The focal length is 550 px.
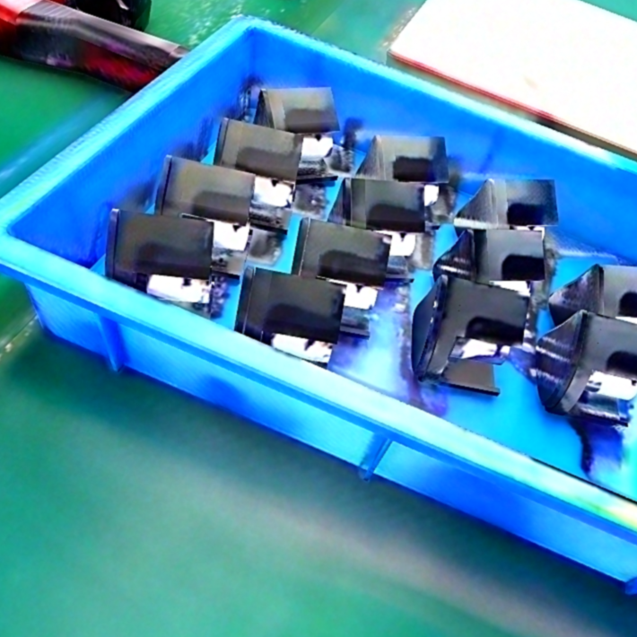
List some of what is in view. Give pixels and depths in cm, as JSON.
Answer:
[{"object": "housing", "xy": [458, 329], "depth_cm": 31.5}]

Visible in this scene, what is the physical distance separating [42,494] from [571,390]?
29.3cm

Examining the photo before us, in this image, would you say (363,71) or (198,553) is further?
(363,71)

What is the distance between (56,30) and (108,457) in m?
0.360

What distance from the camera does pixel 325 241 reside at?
0.330 metres

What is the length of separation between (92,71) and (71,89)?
0.023m

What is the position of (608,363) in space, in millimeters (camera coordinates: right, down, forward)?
(171, 27, 315)

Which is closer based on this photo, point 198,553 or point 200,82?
point 198,553

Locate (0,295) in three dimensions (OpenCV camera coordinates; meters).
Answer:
(-0.189, -0.012, 0.336)

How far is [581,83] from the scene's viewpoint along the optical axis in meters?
0.609

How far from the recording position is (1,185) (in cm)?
39.5

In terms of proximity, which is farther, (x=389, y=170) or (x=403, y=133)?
(x=403, y=133)

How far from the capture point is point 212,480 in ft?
0.923

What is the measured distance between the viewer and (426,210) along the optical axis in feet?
1.461

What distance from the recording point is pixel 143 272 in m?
0.306

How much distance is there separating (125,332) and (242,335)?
0.075 meters

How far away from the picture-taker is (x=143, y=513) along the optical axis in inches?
10.44

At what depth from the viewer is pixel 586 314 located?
31.8cm
